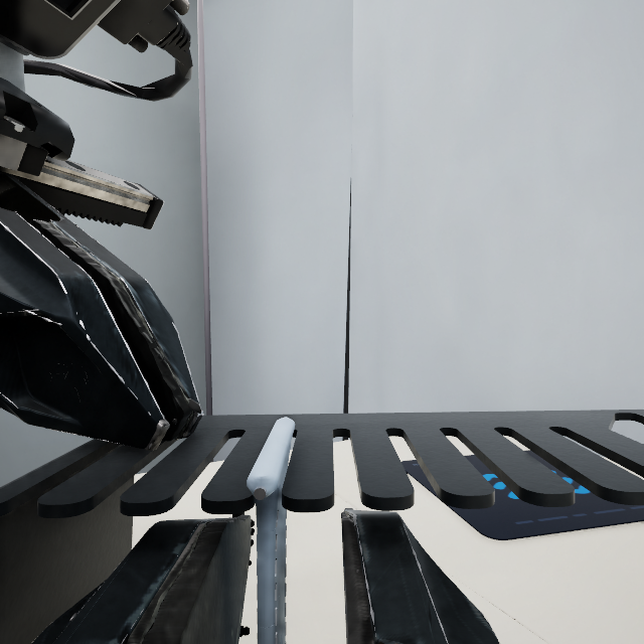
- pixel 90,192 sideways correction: left 61 mm
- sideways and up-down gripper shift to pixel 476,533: right 147 mm / down 148 mm
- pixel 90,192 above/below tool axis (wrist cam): up 81 mm
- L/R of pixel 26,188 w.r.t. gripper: left
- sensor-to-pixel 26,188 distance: 99 mm
